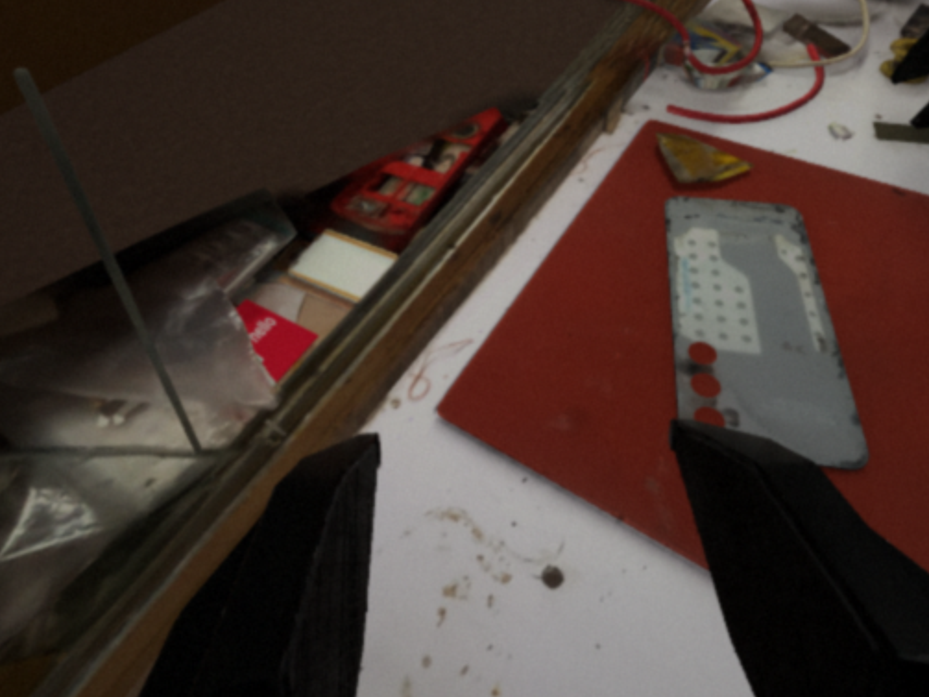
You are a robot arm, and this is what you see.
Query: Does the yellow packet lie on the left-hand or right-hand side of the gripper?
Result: Right.
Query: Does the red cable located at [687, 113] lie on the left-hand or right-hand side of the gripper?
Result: Right.
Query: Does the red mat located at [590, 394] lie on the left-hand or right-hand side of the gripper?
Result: Right.
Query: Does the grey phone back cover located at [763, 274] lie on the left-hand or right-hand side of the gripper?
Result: Right.
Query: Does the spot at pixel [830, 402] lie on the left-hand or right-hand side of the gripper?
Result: Right.
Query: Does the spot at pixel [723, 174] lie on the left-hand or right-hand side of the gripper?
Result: Right.
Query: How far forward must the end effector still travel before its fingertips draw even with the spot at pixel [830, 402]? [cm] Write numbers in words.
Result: Fifteen centimetres.
